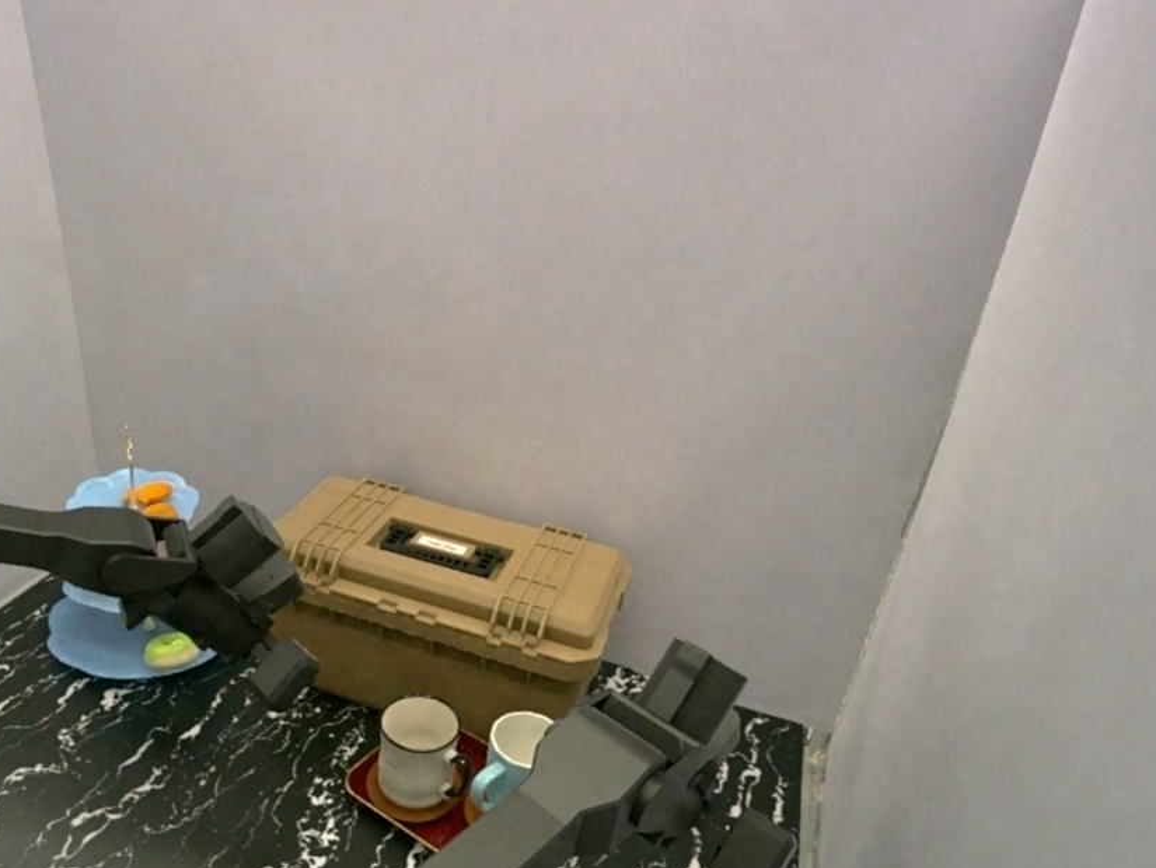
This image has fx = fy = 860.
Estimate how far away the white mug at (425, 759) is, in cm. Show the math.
Physical size ≈ 12.3 cm
Edge pixels: (425, 694), (425, 807)
Apparent size = 807 - 694 = 113 px
Depth = focal length × physical size / apparent size = 860 × 12.3 / 113 = 93.6 cm
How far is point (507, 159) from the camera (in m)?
0.987
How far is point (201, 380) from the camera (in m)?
1.268
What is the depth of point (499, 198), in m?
1.010
